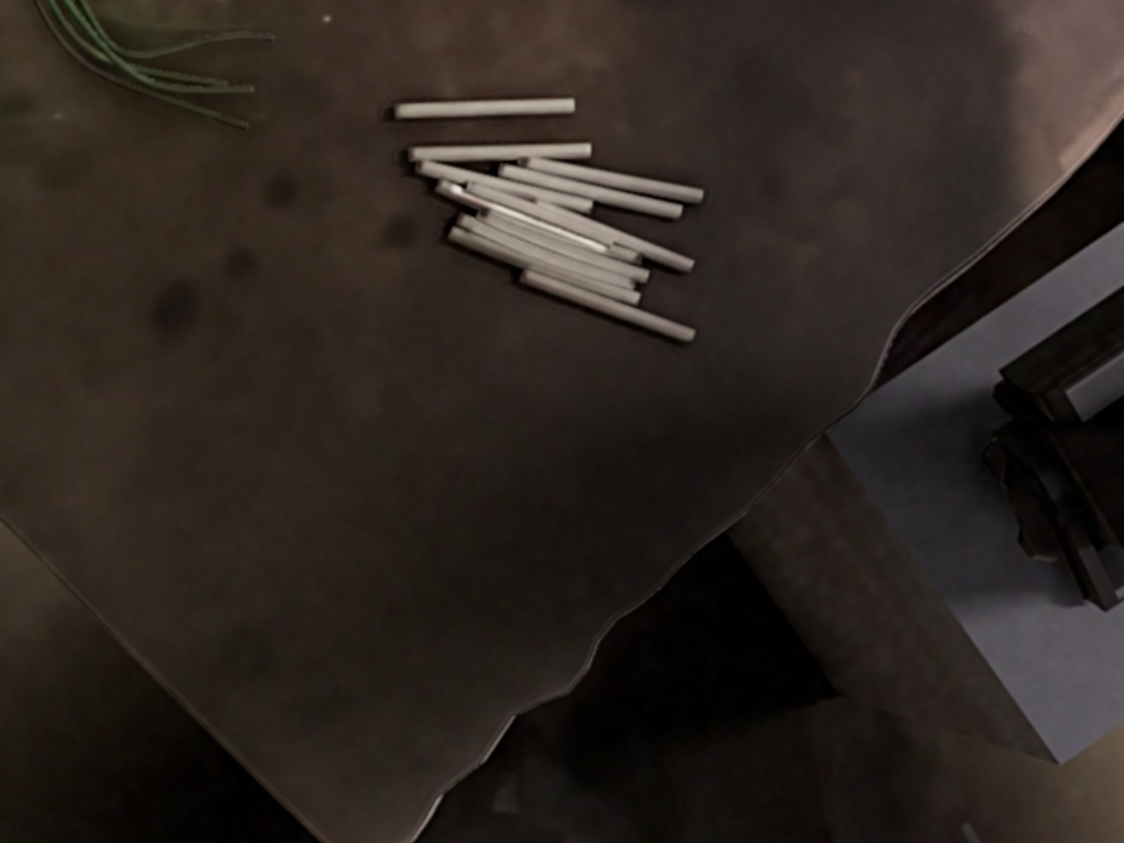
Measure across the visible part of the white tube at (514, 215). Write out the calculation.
Physical span ≈ 7.8 cm
Opposite edges: (436, 186), (640, 262)
Span in the image = √((640 − 436)² + (262 − 186)²) = 218 px
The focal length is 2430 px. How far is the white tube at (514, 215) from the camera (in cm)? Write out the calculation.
Depth = focal length × physical span / span in the image = 2430 × 7.8 / 218 = 86.9 cm
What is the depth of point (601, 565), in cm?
85.3
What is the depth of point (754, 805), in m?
1.674
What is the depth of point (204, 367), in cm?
87.5
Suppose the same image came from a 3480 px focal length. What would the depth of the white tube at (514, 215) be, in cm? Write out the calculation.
Depth = focal length × physical span / span in the image = 3480 × 7.8 / 218 = 124.5 cm
